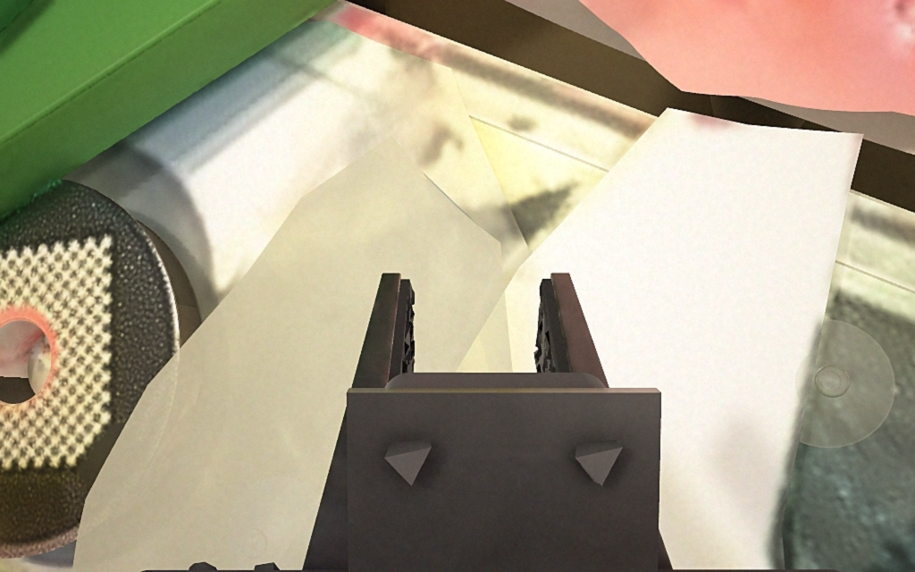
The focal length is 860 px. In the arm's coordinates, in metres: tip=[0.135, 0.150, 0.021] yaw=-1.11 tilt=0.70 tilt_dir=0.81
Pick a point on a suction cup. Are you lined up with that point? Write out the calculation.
Suction cup: at (853, 384)
Where the gripper would land if lowered straight down: (557, 351)
Gap right in the picture ≈ 0.094 m
Gap up in the picture ≈ -0.012 m
Picture right, in the arm's axes = (cos(yaw), sin(yaw)) = (cos(-1.11), sin(-1.11)) = (0.445, -0.896)
Picture up, in the arm's axes = (-sin(yaw), cos(yaw)) = (0.896, 0.445)
Move = gap right × picture right + gap up × picture up = 0.094 × (0.445, -0.896) + (-0.012) × (0.896, 0.445) = (0.031, -0.090) m
New position = tip + move = (0.135, 0.150) + (0.031, -0.090) = (0.166, 0.060) m
Distance to move = √(0.031² + (-0.090)²) = 0.095 m
Lined up (within 0.02 m)? 0.095 ≥ 0.02, so no
